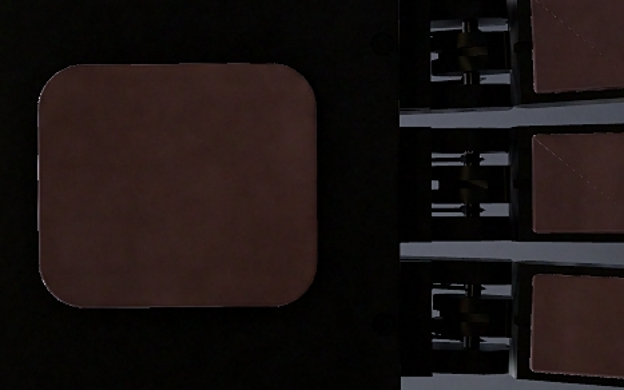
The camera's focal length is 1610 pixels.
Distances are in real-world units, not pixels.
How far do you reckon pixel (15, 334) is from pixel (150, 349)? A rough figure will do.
~3cm

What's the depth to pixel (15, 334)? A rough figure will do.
~38cm

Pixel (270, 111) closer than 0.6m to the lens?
yes

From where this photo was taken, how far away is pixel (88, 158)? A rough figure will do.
~38cm

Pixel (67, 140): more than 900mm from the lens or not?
no

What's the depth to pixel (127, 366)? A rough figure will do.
~38cm

